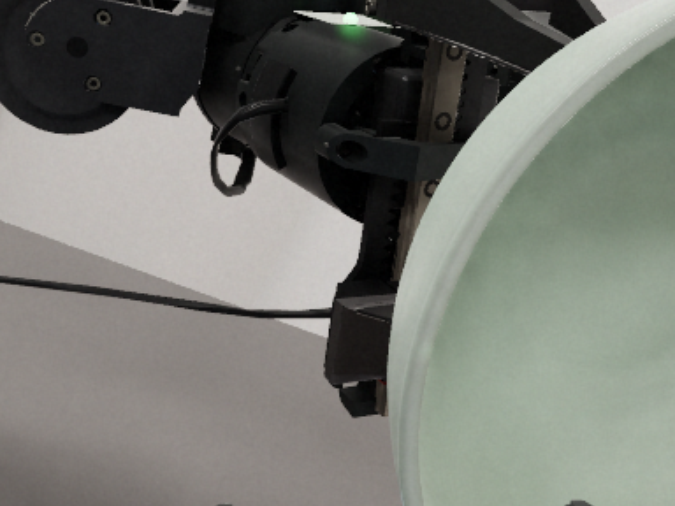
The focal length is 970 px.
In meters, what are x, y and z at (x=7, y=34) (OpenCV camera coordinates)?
(-0.109, -0.073, 0.324)

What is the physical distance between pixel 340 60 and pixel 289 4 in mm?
53

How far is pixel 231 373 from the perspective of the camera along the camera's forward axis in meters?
0.687

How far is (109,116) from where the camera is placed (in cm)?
33.8

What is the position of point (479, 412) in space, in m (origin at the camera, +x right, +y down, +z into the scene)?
(0.029, 0.032, 0.199)

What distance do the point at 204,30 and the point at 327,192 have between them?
8.0cm

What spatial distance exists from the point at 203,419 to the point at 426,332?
49.2cm

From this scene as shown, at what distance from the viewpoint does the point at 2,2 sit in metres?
0.324

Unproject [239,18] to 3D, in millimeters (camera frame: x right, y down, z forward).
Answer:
(-33, -79, 329)

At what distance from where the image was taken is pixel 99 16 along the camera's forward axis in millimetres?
321

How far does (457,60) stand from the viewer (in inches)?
10.47

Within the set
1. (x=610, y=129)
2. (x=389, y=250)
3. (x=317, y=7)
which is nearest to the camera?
(x=610, y=129)

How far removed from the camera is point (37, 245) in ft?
2.366

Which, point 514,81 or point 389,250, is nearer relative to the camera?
point 389,250

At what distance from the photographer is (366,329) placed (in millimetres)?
261

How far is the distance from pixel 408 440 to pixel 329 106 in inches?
5.81

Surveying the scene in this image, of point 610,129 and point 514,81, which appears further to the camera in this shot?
point 514,81

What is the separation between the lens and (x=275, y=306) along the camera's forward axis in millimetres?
1535

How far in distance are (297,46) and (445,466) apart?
0.524 feet

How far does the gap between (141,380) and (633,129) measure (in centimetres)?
47.4

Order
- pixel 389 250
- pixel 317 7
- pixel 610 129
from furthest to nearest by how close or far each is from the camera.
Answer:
pixel 317 7
pixel 389 250
pixel 610 129

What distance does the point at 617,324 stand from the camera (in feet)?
0.689
